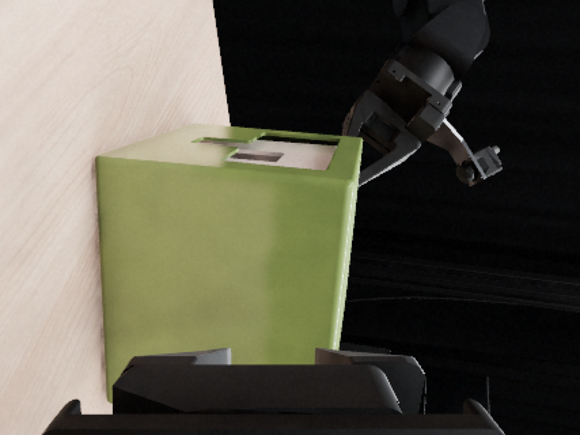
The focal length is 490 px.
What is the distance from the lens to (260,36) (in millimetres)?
1504

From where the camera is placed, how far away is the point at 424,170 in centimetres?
173.5

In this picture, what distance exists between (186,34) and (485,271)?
1551 millimetres

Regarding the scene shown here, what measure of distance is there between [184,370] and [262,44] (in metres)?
1.529

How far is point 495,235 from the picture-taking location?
180.5 centimetres

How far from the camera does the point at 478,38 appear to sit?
1.442ft

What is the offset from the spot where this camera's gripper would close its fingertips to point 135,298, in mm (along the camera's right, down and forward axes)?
(-73, -20, 44)

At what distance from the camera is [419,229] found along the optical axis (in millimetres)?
1836

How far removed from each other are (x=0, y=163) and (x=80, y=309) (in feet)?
0.302

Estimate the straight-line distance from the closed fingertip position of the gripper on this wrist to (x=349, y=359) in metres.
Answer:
0.080

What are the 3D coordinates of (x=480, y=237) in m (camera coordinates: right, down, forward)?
(0.684, 0.071, 1.805)

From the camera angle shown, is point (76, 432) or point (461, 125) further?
point (461, 125)

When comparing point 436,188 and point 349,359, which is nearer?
point 349,359

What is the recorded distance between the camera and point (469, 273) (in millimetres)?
1692

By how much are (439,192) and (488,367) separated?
745 millimetres

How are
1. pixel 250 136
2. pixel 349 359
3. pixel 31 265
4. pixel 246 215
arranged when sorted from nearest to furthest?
pixel 349 359 → pixel 31 265 → pixel 246 215 → pixel 250 136

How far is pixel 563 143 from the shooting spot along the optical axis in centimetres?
154.6

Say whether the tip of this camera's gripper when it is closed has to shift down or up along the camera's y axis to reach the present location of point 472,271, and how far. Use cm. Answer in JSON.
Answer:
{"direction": "down", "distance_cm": 11.8}

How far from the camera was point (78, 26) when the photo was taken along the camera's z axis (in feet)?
0.699

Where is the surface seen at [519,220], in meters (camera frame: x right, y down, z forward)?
(0.833, 0.012, 1.826)

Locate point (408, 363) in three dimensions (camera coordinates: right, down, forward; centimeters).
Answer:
(3.2, 3.9, 13.4)

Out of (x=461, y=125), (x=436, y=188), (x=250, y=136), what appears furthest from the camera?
(x=436, y=188)

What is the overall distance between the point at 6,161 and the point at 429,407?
2.085 m

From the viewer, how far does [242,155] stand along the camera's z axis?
0.357 m

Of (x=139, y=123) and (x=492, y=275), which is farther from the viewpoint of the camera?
(x=492, y=275)

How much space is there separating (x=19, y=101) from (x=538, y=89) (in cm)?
155.4

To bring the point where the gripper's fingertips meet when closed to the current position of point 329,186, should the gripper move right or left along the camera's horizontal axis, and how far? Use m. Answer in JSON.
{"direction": "right", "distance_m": 0.025}
